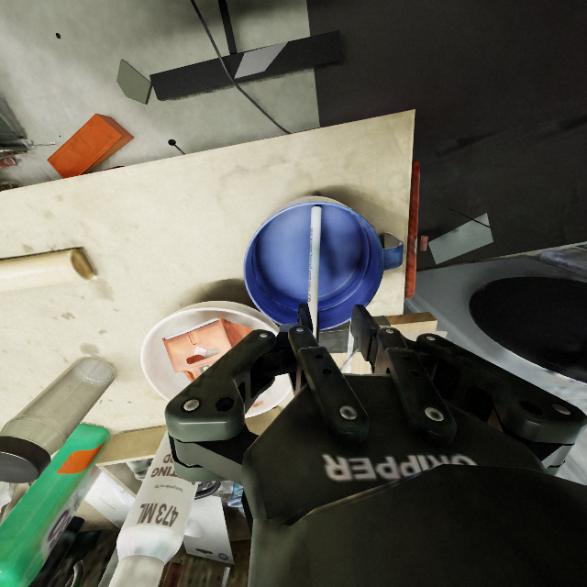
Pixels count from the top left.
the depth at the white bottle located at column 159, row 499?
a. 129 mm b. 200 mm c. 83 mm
b.
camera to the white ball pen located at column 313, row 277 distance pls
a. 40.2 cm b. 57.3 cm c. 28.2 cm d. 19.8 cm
d.
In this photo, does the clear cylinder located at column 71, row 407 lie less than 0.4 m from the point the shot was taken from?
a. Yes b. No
a.
